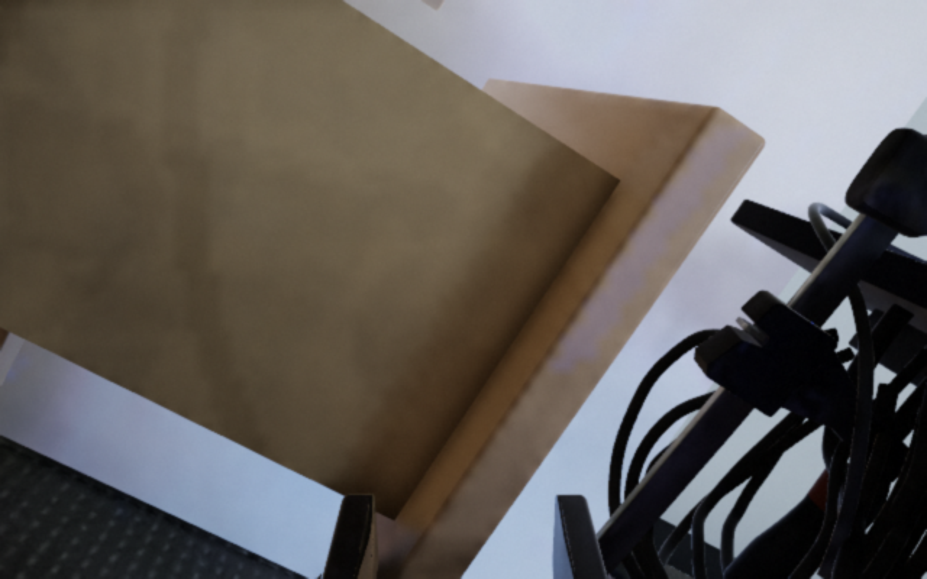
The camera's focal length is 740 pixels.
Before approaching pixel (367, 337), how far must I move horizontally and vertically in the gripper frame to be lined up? Left: 22 millimeters, then up: 44 millimeters
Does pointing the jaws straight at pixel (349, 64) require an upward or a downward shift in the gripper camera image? Up
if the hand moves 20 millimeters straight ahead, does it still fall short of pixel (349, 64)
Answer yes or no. No
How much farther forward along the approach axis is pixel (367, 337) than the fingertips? Roughly 7 millimeters
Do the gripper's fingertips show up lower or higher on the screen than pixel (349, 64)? Lower
